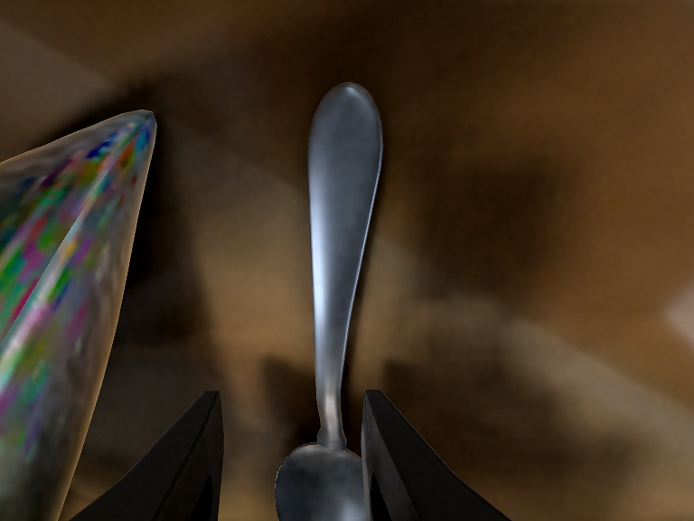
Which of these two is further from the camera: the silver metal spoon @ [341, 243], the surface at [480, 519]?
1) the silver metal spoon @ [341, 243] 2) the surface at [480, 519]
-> 1
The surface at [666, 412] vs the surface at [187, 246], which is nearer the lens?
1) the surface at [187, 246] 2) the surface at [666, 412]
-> 1
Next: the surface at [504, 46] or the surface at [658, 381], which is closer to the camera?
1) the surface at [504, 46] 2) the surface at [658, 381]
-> 1
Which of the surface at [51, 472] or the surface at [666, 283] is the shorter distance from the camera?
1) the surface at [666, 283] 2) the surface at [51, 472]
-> 2
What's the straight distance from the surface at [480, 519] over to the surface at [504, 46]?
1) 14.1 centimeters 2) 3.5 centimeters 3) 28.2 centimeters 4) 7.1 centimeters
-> 4
